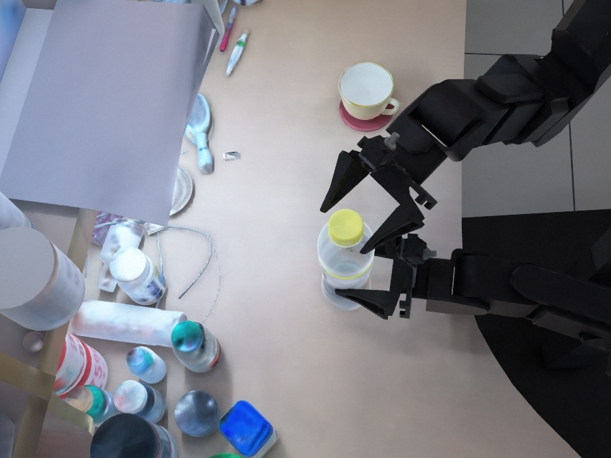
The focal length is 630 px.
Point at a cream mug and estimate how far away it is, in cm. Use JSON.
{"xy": [363, 80], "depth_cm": 107.1}
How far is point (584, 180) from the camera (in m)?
1.798
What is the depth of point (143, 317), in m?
0.924
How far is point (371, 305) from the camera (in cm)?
85.6
